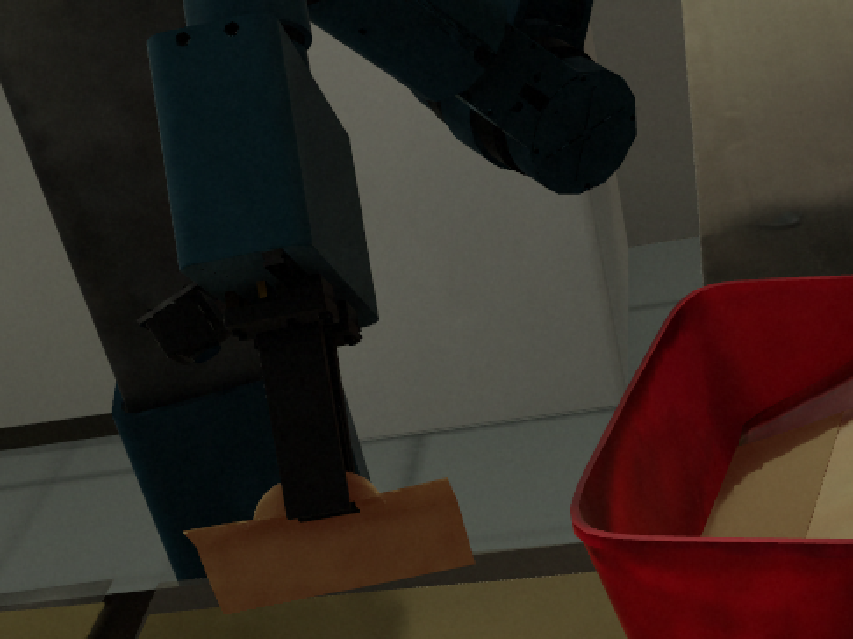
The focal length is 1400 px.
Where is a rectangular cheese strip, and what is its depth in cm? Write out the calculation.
Location: (276, 560)
Endpoints: (200, 559), (459, 507)
Size in the image = √((459 − 200)² + (559 − 507)²) = 264 px
Real size ≈ 10.2 cm
Depth = focal length × real size / size in the image = 1400 × 10.2 / 264 = 54.1 cm
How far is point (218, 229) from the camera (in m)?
0.469
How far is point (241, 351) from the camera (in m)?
0.895
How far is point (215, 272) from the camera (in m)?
0.483
